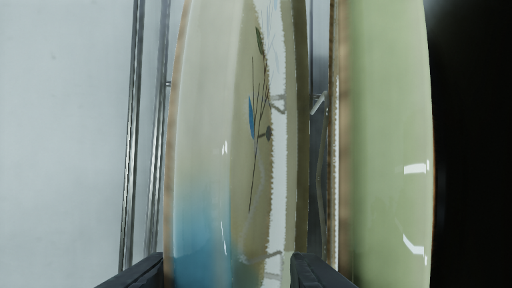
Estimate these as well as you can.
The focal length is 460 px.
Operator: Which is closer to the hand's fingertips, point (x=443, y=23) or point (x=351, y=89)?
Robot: Point (x=351, y=89)
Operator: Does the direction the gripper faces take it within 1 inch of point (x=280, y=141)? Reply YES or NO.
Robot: NO
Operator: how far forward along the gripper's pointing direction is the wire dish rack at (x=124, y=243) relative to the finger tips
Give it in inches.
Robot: About 1.5 inches
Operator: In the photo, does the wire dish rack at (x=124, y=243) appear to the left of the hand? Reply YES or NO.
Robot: YES
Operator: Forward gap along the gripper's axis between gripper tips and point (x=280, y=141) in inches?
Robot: About 3.3 inches
